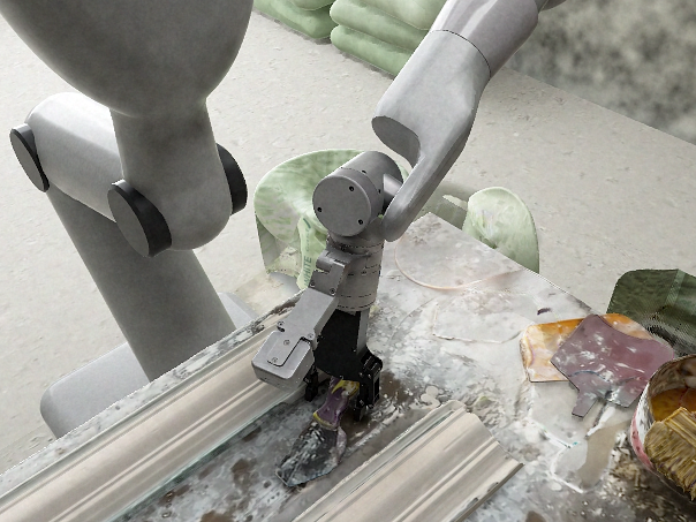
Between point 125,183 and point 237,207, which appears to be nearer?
point 125,183

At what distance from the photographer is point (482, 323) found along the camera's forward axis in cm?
85.9

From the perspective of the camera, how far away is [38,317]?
6.162 feet

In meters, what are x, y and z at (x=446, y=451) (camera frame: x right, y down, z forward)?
(0.103, 0.198, 0.690)

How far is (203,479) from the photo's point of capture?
69.9 cm

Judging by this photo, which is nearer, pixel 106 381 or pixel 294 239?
pixel 106 381

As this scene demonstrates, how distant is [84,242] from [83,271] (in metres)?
1.017

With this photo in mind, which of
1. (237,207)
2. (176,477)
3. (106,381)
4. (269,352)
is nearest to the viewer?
(269,352)

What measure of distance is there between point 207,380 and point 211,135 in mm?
295

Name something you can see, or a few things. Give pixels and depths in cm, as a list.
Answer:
- purple handled scraper [314, 445]: 71.6 cm
- orange scraper [534, 339]: 83.4 cm
- mauve plastic scraper [620, 357]: 80.7 cm

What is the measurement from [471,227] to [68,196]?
0.856m

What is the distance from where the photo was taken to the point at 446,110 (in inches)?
23.58

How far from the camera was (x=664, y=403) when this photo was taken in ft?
2.449

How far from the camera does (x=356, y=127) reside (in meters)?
2.584

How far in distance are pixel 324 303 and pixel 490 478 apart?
0.856 ft

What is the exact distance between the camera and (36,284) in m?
1.978

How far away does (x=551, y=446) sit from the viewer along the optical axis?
28.54 inches

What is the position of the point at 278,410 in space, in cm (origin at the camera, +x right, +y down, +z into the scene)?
(-7.9, 17.1, 75.9)
